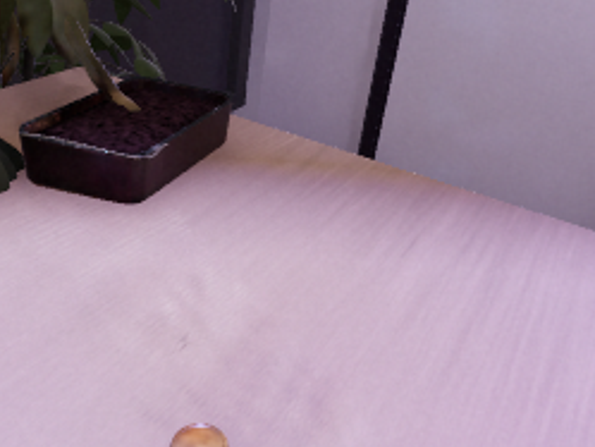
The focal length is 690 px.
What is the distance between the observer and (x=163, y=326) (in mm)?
364

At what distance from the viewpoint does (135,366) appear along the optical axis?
333 millimetres

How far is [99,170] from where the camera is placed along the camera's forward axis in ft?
1.505

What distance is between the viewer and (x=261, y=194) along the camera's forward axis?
514 mm

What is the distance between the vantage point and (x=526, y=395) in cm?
35.6

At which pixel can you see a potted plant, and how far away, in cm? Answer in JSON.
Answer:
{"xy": [68, 144], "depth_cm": 45.3}

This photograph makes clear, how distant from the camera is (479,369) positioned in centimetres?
36.9

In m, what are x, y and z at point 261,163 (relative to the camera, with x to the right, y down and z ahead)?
(-0.030, -0.047, 0.562)

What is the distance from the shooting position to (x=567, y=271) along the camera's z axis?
47.7cm

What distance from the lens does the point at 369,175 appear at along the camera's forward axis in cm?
57.1

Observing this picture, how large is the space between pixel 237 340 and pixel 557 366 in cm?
17.7

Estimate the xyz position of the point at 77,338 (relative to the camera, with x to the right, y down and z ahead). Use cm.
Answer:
(-11.2, 5.9, 34.6)
